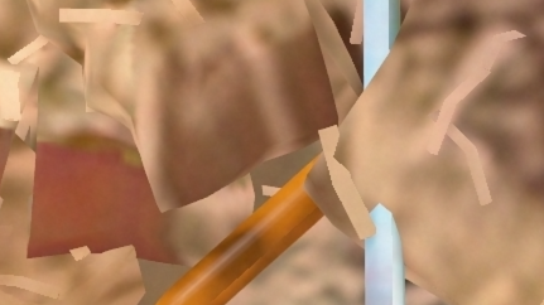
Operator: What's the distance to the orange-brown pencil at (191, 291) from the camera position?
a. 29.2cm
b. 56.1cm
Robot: b
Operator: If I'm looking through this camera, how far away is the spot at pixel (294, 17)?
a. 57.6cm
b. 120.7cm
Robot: a
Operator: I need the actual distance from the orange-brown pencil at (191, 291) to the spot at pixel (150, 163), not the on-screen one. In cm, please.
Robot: 2.4cm
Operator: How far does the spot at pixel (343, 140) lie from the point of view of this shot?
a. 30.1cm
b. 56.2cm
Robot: b
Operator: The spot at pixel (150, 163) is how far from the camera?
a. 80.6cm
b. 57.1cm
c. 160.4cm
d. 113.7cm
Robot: b
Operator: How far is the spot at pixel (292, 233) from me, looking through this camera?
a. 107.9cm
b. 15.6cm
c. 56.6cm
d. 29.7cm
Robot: c
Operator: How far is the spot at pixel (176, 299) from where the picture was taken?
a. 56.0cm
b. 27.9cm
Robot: a
